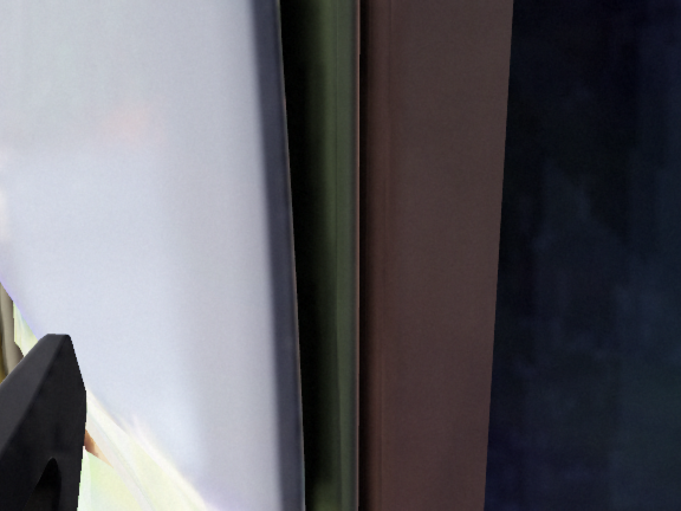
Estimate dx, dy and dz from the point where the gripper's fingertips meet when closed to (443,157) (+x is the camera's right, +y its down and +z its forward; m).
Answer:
(0.010, -0.031, 0.067)

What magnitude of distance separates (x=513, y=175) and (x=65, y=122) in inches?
15.60

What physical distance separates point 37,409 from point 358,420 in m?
0.11

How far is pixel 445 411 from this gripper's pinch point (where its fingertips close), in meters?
0.09

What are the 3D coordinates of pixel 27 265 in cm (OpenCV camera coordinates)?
(-10.8, 0.3, 37.5)

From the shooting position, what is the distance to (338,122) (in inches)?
7.61

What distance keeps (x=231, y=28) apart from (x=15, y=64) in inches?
7.08

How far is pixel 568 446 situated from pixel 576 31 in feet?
0.78

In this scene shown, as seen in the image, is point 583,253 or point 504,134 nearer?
point 504,134

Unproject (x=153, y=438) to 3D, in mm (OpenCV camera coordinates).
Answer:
(-45, 44, 259)

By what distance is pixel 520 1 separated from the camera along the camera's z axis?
61.4 centimetres

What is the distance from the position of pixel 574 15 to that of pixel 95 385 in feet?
1.19

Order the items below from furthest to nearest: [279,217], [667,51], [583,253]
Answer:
[583,253] > [667,51] > [279,217]

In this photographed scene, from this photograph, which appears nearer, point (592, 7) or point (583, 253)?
point (592, 7)

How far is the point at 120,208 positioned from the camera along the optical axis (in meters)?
0.25

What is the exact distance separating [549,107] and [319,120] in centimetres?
42.9

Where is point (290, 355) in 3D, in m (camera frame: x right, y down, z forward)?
(-0.009, 0.018, 0.194)

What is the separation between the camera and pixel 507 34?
0.20m

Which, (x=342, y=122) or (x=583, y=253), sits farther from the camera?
(x=583, y=253)

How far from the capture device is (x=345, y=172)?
196 millimetres

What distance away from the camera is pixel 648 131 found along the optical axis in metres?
0.53

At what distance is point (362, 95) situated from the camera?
0.20 metres

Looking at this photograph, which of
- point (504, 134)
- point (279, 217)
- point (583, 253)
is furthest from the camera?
point (583, 253)

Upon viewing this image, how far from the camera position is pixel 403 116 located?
19.8cm

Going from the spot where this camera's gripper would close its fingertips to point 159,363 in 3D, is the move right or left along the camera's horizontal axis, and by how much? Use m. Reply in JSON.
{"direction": "left", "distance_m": 0.049}

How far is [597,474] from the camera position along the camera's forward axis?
1.999ft

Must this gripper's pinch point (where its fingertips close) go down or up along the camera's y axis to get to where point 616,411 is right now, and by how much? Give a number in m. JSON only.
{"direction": "down", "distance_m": 0.072}
